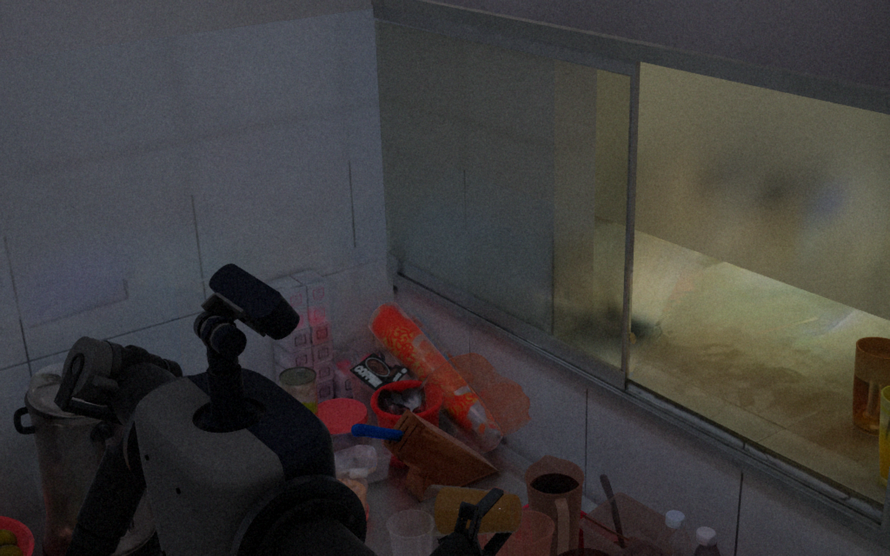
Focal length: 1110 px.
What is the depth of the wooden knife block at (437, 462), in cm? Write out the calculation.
Real span ≈ 15.4 cm
Edge pixels: (412, 496), (455, 438)
Span in the image = sqrt((455 - 412)^2 + (496 - 438)^2) = 72 px
Depth = focal length * real span / span in the image = 1110 * 15.4 / 72 = 237.4 cm
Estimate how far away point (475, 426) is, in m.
2.545
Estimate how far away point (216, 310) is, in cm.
137.4
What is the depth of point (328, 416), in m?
2.575
